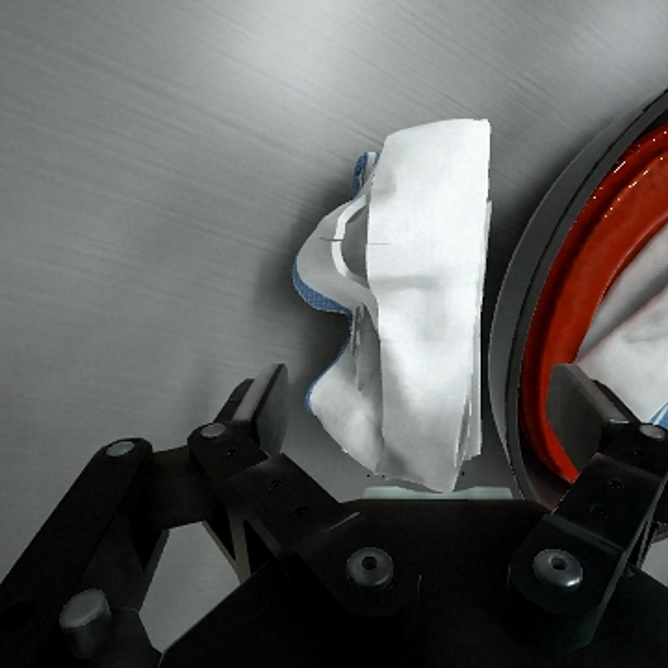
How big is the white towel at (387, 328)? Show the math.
Actual size ≈ 13.7 cm
Edge pixels: (381, 474), (397, 131)
Size in the image = √((397 − 381)² + (474 − 131)²) = 343 px
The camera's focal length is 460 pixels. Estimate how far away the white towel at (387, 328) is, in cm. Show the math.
Distance = focal length × actual size ÷ size in the image = 460 × 13.7 ÷ 343 = 18.4 cm
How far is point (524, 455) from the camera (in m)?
0.307
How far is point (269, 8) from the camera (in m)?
0.185
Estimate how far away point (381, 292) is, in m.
0.171
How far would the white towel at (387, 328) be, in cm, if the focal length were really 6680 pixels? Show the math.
Distance = focal length × actual size ÷ size in the image = 6680 × 13.7 ÷ 343 = 266.8 cm
